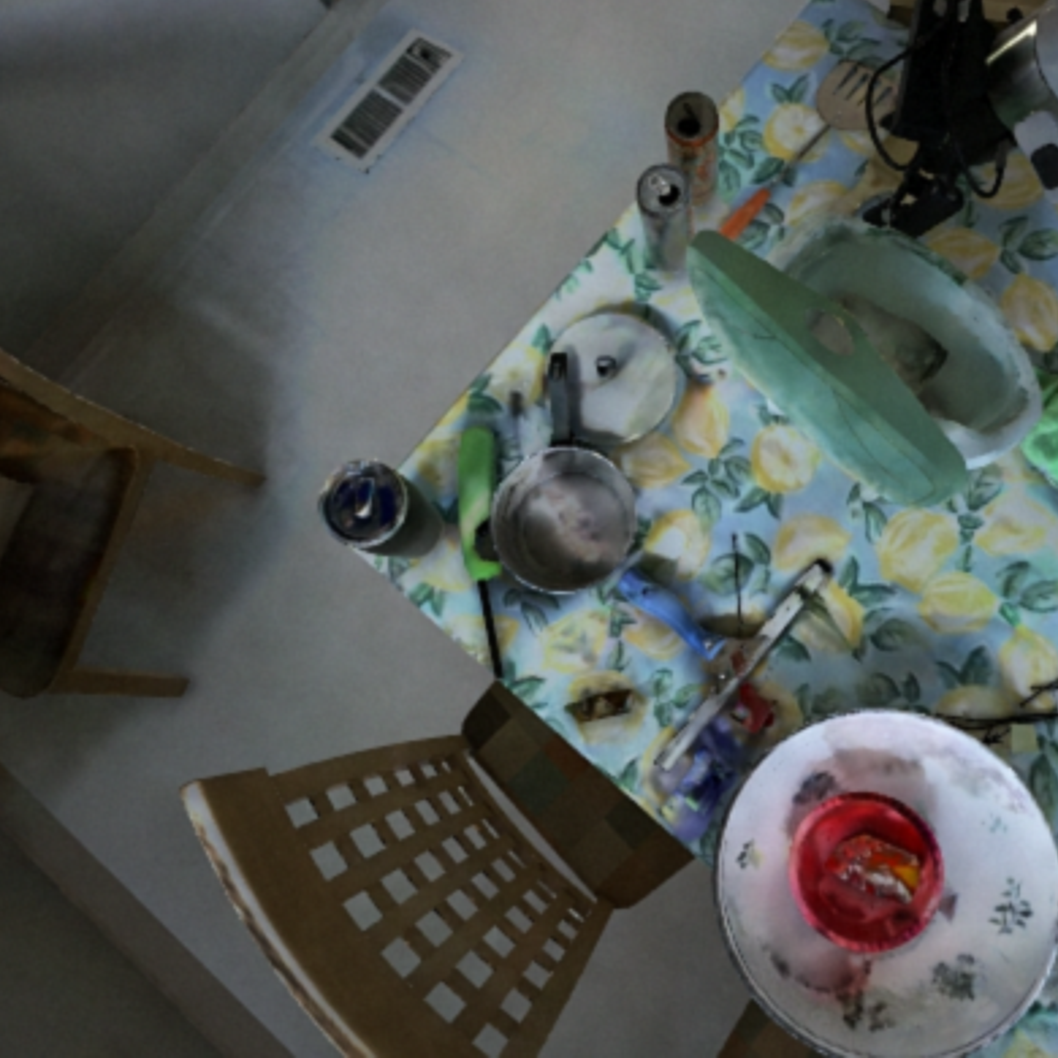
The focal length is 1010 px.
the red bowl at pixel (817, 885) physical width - 14.6 cm
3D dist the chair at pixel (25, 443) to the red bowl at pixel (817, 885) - 134.9 cm
